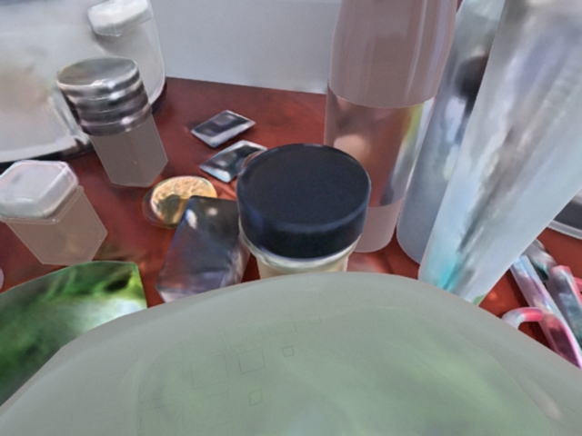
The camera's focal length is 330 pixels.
Input: Straight-line distance, the spot at pixel (486, 284) to the spice container at pixel (55, 226) (mm)? Return JSON.
Output: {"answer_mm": 263}
Input: how far is the small container at pixel (115, 98) from the spot at pixel (494, 86) in real life
Give it in mm. Return JSON.
Output: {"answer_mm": 247}
Input: I want to know how far the spice container at pixel (55, 226) is from the camera. Give it in mm. Return JSON.
Output: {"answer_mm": 218}
